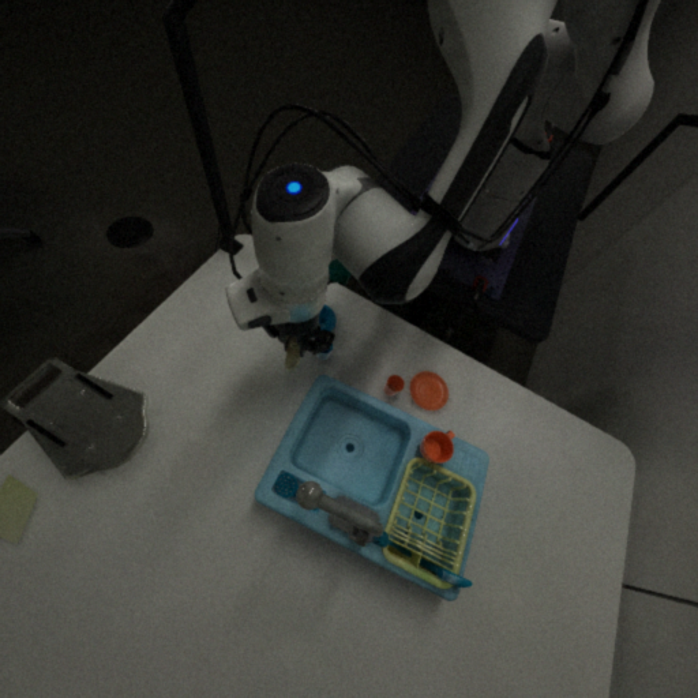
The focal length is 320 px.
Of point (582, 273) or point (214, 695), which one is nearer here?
point (214, 695)

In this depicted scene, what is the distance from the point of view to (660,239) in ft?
3.94

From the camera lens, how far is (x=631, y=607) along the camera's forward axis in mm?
632

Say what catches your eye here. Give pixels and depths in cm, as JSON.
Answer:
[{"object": "orange cup", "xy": [432, 443], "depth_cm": 63.2}, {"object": "gray metal mounting plate", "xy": [86, 405], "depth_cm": 65.1}, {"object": "blue toy sink", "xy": [329, 412], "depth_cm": 69.4}, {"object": "yellow green dish rack", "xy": [432, 578], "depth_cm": 53.4}, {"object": "orange plate", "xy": [434, 389], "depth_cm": 79.3}, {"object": "grey toy faucet", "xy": [366, 525], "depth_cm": 41.4}]

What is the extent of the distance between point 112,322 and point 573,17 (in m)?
1.72

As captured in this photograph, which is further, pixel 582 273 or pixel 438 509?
pixel 582 273

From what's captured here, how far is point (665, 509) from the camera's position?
67.2cm

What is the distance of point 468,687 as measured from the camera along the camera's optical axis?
56.4cm

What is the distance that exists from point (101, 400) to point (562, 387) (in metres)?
1.49

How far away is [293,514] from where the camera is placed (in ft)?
1.81

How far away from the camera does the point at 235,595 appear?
0.57m

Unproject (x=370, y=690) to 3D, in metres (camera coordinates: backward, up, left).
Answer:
(-0.544, -0.581, -0.036)

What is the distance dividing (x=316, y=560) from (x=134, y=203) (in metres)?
1.97

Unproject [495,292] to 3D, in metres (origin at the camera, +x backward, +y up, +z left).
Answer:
(-0.794, 0.141, -0.364)

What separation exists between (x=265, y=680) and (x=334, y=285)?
2.680 ft

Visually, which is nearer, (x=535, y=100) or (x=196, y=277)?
(x=535, y=100)

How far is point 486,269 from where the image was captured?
0.82m

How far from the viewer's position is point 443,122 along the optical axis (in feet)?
3.68
